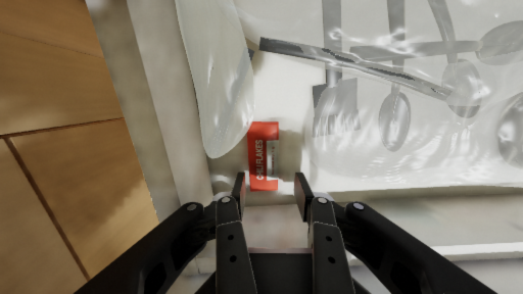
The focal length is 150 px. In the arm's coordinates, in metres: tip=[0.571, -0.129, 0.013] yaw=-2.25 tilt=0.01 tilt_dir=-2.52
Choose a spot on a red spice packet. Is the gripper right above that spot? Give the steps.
Red spice packet: pixel (265, 181)
Spot straight below the gripper: (269, 177)
Gap right in the picture ~ -0.004 m
Gap up in the picture ~ -0.005 m
Picture right, in the arm's axes = (cos(yaw), sin(yaw)) = (cos(-2.25), sin(-2.25)) = (-0.628, -0.778)
Picture up, in the arm's axes = (-sin(yaw), cos(yaw)) = (0.778, -0.628)
Move = gap right * picture right + gap up * picture up = -0.004 * (-0.628, -0.778) + (-0.005) * (0.778, -0.628) = (-0.001, 0.006) m
Goal = tip + move = (0.571, -0.129) + (-0.001, 0.006) = (0.570, -0.123) m
Length of the move = sqrt((-0.001)**2 + 0.006**2) = 0.006 m
Lined up (within 0.02 m)? 0.006 < 0.02, so yes
